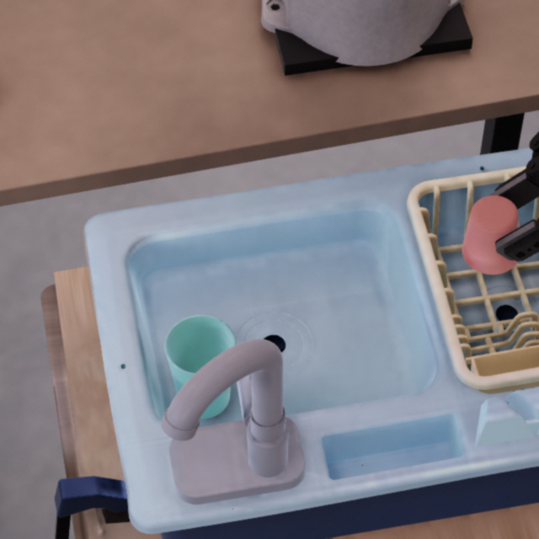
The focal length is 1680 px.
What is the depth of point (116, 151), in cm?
144.4
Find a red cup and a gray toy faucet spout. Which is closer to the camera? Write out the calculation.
Red cup: pixel (483, 214), depth ≈ 120.7 cm
Gray toy faucet spout: pixel (224, 367), depth ≈ 98.4 cm
Depths: 98.4 < 120.7
Closer to the camera: gray toy faucet spout
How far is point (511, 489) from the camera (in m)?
1.175
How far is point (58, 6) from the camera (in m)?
1.549
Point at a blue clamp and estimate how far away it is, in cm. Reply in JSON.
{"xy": [97, 495], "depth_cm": 116.7}
